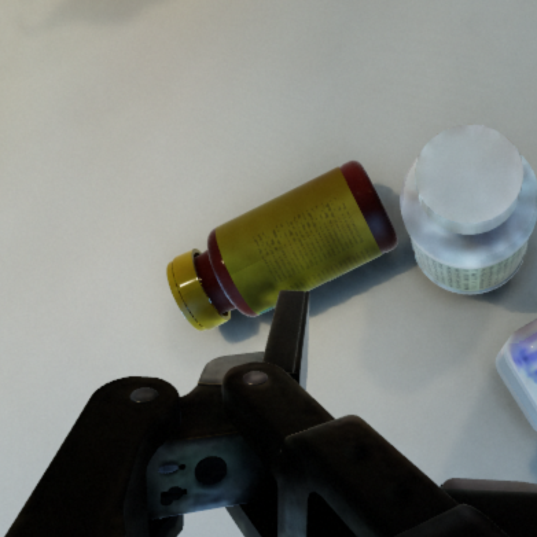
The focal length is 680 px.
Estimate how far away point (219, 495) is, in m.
0.11
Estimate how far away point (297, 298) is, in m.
0.15
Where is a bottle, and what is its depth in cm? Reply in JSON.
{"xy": [261, 247], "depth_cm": 31.1}
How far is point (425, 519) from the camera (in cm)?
8.0
